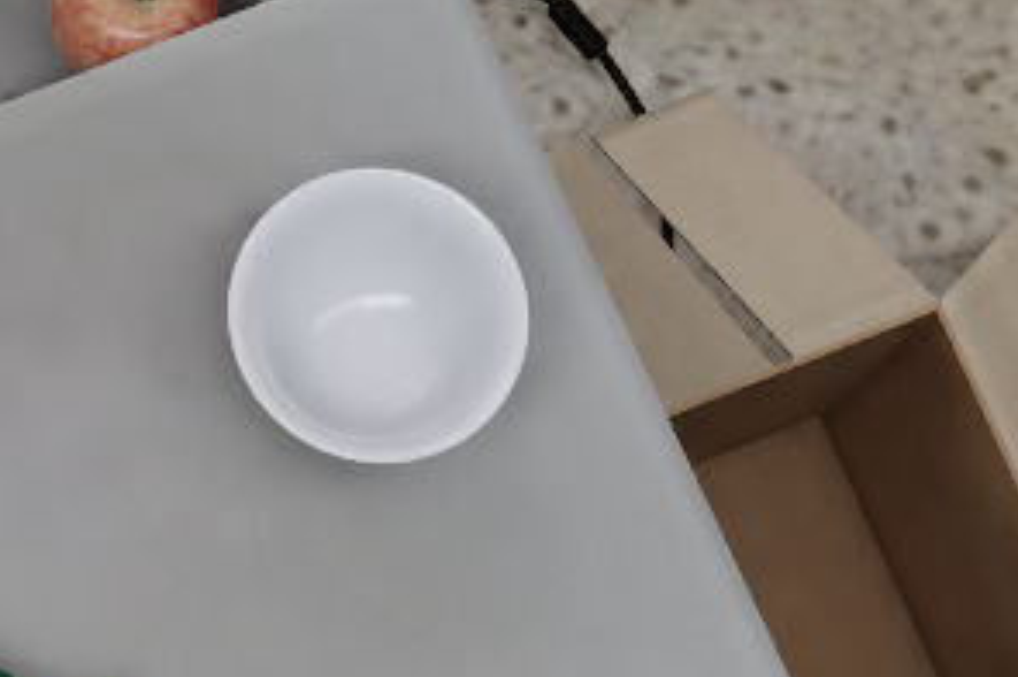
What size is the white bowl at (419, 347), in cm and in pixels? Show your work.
Physical span ≈ 12.2 cm
Edge pixels: (228, 316), (527, 316)
Span in the image = 527 − 228 = 299 px
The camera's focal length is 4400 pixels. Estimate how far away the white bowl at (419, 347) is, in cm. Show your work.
Distance from the camera = focal length × physical span ÷ span in the image = 4400 × 12.2 ÷ 299 = 179.5 cm
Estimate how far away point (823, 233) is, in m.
2.44
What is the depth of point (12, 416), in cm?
182.3
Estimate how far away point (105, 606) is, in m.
1.81
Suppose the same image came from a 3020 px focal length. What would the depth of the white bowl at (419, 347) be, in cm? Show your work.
Distance from the camera = focal length × physical span ÷ span in the image = 3020 × 12.2 ÷ 299 = 123.2 cm
